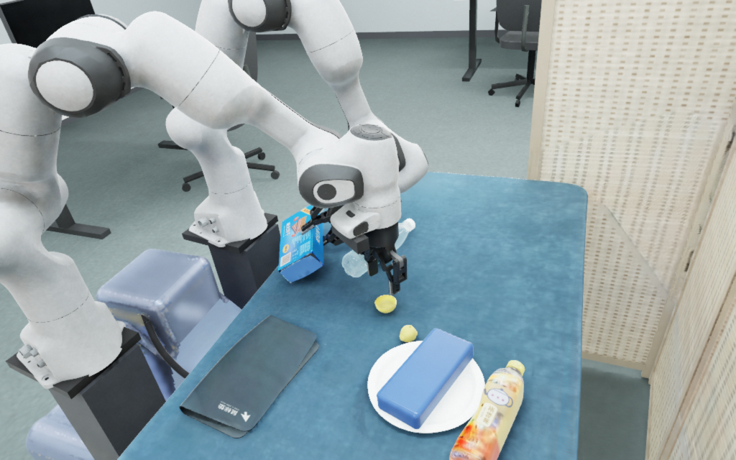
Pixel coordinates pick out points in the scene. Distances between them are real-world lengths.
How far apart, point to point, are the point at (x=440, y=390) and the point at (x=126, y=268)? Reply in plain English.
I get 0.851 m.
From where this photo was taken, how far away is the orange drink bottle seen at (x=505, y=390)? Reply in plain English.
0.809 m.
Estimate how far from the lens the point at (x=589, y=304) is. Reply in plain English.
Approximately 1.700 m.
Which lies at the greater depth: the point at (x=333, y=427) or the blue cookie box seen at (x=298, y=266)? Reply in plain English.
The blue cookie box seen at (x=298, y=266) lies farther out.
